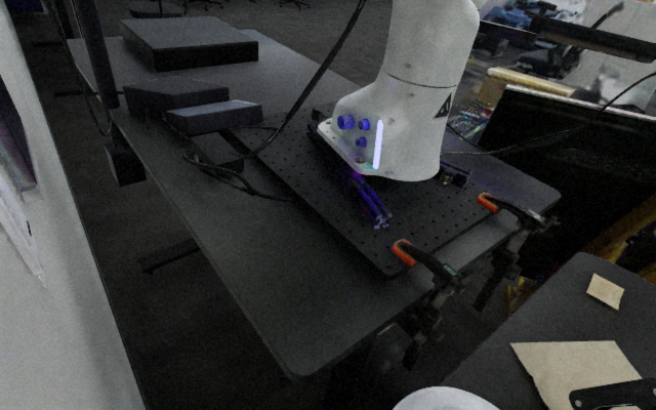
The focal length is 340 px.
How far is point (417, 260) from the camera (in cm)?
44.1
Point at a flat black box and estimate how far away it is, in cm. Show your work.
Position in the image: (204, 49)
Edge pixels: (130, 46), (258, 41)
Apparent size = √((258 − 130)² + (46 − 41)²) = 128 px
Actual size ≈ 36.0 cm
Distance from the camera = focal length × actual size ÷ apparent size = 340 × 36.0 ÷ 128 = 95.6 cm
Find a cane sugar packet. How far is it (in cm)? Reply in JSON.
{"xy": [607, 288], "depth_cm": 57.3}
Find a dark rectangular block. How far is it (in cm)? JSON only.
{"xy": [227, 115], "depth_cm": 65.5}
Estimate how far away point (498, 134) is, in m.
0.998
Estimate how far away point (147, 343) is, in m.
1.283
